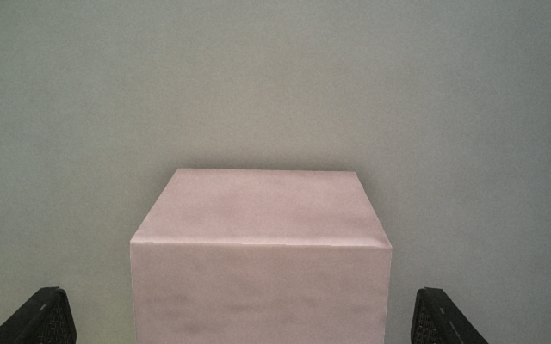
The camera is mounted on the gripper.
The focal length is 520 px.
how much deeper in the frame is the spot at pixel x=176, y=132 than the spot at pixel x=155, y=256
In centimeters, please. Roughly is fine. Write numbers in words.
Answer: Five centimetres
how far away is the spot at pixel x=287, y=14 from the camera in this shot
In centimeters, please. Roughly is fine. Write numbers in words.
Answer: Sixteen centimetres
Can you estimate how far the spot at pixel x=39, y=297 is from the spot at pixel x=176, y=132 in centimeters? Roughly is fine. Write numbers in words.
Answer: Six centimetres
